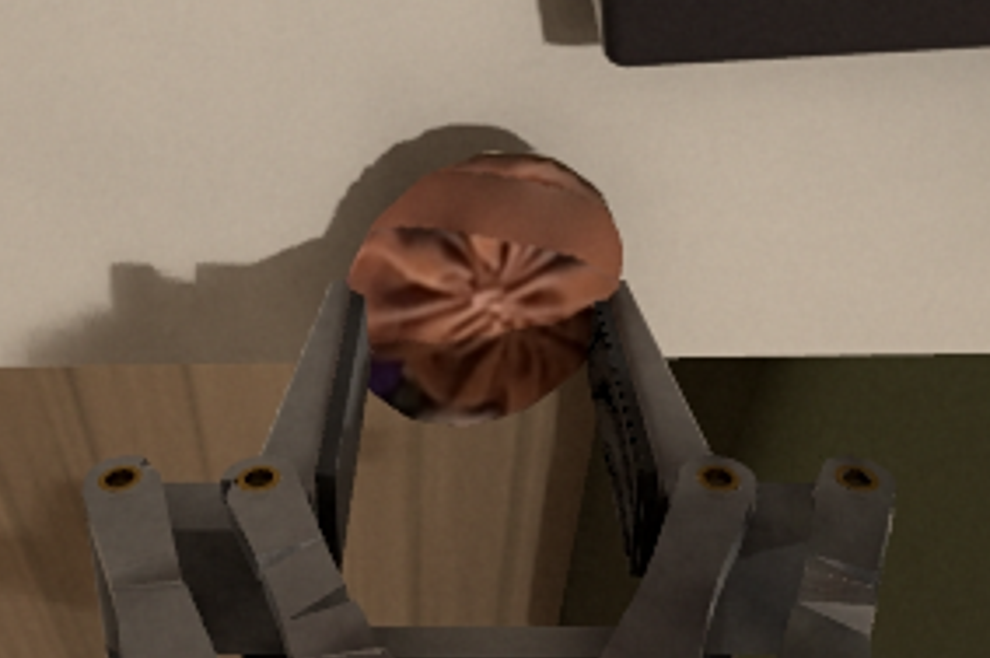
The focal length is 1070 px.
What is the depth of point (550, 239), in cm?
20.3
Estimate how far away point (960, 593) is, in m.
0.837
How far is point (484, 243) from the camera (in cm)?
20.4
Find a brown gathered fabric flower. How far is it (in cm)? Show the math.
Location: (501, 246)
Edge pixels: (367, 327), (622, 242)
Span in the image = sqrt((622 - 367)**2 + (327 - 242)**2) = 269 px
True span ~ 5.4 cm
Distance from the camera = focal length * true span / span in the image = 1070 * 5.4 / 269 = 21.5 cm
